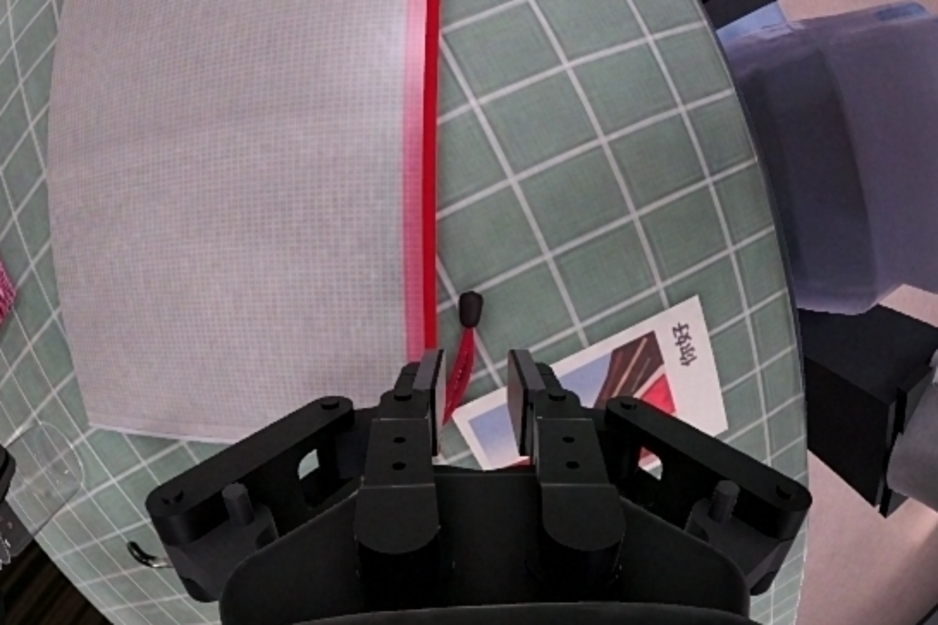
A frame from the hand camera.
point (544, 64) offset left or right of the fingertips - Right by 3 centimetres.
end effector approach offset of point (742, 236) - 7 centimetres.
point (742, 236) height off gripper centerline, wrist view - Up by 5 centimetres.
sideways alignment to point (135, 221) - Left by 18 centimetres.
TCP approach distance point (135, 221) - 5 centimetres.
